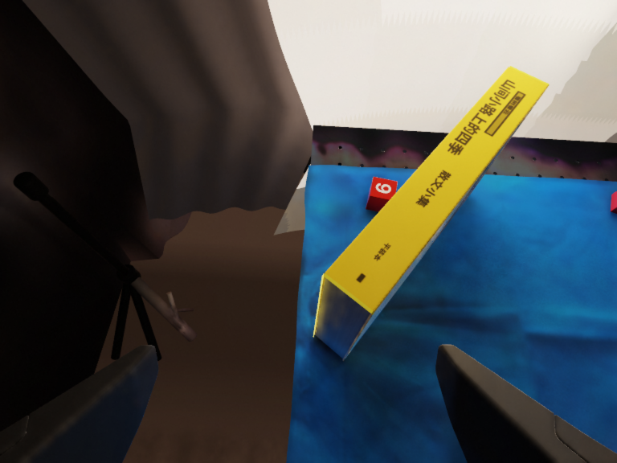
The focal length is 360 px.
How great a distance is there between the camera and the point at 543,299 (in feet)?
1.298

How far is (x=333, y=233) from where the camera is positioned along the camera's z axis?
0.430 meters

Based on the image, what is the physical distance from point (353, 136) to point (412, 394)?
13.30 inches

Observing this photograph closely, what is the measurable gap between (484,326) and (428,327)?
5.9cm

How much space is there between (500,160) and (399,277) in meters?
0.365

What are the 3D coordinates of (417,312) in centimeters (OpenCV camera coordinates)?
(11.7, 8.7, 38.4)

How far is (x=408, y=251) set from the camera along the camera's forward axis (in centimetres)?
23.3

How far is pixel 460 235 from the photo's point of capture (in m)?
0.433

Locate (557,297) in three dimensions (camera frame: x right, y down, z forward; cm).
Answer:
(27.7, 7.3, 39.7)

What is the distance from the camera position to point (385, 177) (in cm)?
47.3

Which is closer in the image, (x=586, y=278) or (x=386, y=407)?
(x=386, y=407)

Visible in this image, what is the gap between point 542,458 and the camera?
0.067 metres

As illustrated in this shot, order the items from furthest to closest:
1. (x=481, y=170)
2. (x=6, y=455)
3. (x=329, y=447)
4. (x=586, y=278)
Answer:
(x=586, y=278), (x=329, y=447), (x=481, y=170), (x=6, y=455)

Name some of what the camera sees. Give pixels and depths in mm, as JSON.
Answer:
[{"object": "yellow box", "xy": [380, 272], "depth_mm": 225}]

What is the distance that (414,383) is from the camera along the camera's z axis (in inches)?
13.80

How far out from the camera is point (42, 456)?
0.068m

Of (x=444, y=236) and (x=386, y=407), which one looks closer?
(x=386, y=407)
